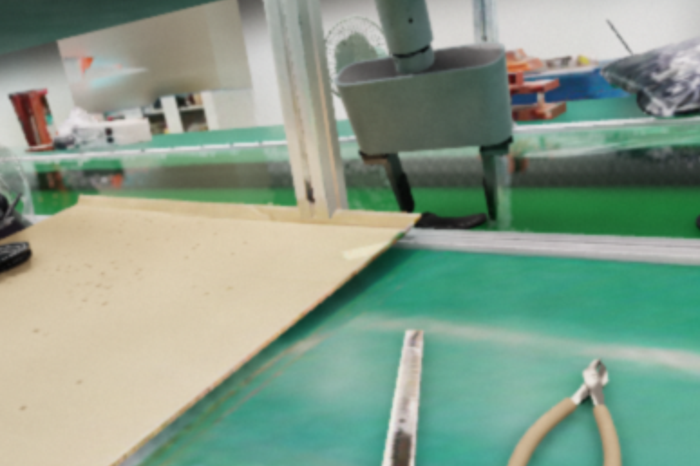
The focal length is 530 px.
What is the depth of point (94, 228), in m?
0.685
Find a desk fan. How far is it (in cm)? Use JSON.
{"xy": [351, 51], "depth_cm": 146.2}
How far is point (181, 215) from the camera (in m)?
0.668
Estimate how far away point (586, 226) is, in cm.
52.7
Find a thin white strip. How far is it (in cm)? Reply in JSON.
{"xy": [402, 456], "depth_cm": 24.7}
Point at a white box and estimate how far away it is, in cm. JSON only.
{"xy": [84, 139], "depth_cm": 204.3}
